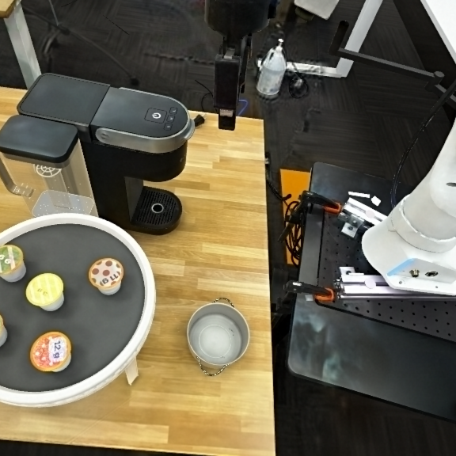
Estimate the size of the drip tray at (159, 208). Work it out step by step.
Actual size ≈ 11.0 cm
Edges: (136, 207), (181, 216)
Apparent size = sqrt((181 - 136)^2 + (216 - 207)^2) = 46 px
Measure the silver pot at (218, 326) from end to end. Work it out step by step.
Actual size ≈ 12.7 cm
Edges: (199, 308), (235, 361)
Apparent size = sqrt((235 - 199)^2 + (361 - 308)^2) = 64 px
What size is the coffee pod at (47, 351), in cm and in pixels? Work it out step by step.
Actual size ≈ 5.1 cm
Edges: (30, 351), (70, 351)
Apparent size = 70 - 30 = 40 px
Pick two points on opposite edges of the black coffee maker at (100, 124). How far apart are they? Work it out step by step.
Actual size ≈ 29.6 cm
Edges: (42, 74), (164, 181)
Apparent size = sqrt((164 - 42)^2 + (181 - 74)^2) = 162 px
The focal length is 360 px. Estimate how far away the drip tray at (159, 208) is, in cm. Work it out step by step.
Distance = focal length * actual size / apparent size = 360 * 11.0 / 46 = 86.1 cm
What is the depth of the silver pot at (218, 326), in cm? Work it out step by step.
Distance = focal length * actual size / apparent size = 360 * 12.7 / 64 = 71.4 cm
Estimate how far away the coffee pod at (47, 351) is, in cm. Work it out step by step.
Distance = focal length * actual size / apparent size = 360 * 5.1 / 40 = 45.9 cm
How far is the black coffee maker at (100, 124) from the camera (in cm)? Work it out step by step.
Distance = focal length * actual size / apparent size = 360 * 29.6 / 162 = 65.8 cm
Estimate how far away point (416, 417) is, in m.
1.40
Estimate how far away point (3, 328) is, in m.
0.50
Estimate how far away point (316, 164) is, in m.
1.04
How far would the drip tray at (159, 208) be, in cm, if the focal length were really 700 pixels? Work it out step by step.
Distance = focal length * actual size / apparent size = 700 * 11.0 / 46 = 167.4 cm
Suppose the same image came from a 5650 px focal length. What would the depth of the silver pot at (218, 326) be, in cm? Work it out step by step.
Distance = focal length * actual size / apparent size = 5650 * 12.7 / 64 = 1121.2 cm
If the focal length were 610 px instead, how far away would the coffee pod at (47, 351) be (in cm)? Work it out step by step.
Distance = focal length * actual size / apparent size = 610 * 5.1 / 40 = 77.8 cm
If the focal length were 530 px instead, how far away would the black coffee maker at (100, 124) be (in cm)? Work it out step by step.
Distance = focal length * actual size / apparent size = 530 * 29.6 / 162 = 96.8 cm
